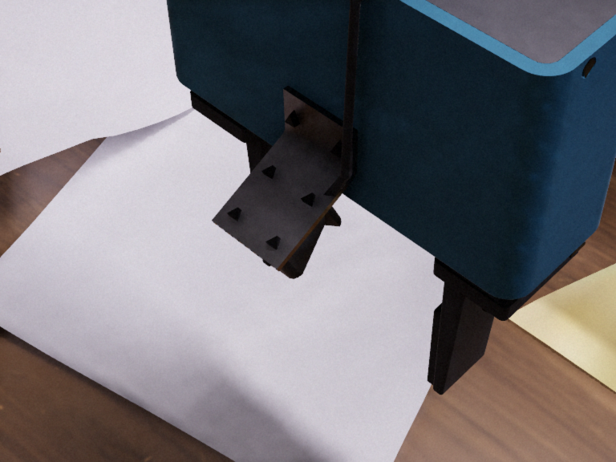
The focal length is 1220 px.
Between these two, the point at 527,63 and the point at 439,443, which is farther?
the point at 439,443

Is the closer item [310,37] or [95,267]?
[310,37]

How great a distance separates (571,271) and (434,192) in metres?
0.25

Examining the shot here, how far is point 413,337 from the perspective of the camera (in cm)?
53.5

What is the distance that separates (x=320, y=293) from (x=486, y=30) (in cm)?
28.2

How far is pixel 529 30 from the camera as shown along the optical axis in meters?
0.28

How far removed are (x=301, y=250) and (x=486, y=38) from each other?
10.0 cm

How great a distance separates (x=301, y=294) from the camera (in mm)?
553

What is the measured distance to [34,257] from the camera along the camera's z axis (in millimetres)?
570

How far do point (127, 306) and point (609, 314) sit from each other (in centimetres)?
21.6

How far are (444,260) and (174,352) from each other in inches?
8.69

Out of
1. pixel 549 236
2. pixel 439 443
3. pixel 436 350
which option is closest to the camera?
pixel 549 236

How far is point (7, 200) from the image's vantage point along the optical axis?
0.60 m

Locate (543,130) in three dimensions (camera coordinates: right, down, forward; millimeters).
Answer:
(55, -24, 286)

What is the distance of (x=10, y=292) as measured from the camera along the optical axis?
555mm

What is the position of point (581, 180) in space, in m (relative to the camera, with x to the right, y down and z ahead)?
(0.072, -0.013, 0.318)

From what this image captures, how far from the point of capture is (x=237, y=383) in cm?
52.5

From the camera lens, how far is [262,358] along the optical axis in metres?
0.53

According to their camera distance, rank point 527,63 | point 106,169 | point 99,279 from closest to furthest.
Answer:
point 527,63 < point 99,279 < point 106,169

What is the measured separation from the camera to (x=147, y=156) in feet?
2.02

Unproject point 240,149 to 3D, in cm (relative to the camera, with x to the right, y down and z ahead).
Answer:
(-3.4, -4.1, 61.5)

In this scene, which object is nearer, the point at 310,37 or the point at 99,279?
the point at 310,37

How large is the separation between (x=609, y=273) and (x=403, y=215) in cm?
24.0
